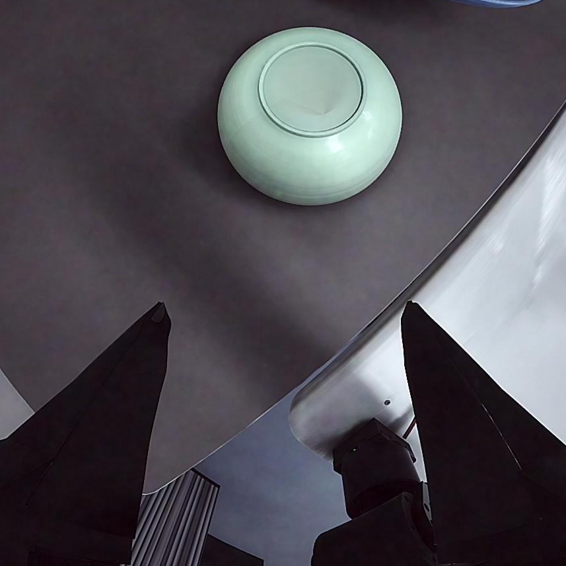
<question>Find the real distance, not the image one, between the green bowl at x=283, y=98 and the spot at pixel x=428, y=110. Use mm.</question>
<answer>about 127 millimeters</answer>
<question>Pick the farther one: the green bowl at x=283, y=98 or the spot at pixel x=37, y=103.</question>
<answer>the spot at pixel x=37, y=103</answer>
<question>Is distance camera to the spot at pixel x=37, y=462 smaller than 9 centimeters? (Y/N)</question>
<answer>Y</answer>
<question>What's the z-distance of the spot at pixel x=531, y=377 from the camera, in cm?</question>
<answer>about 23.8 centimeters</answer>
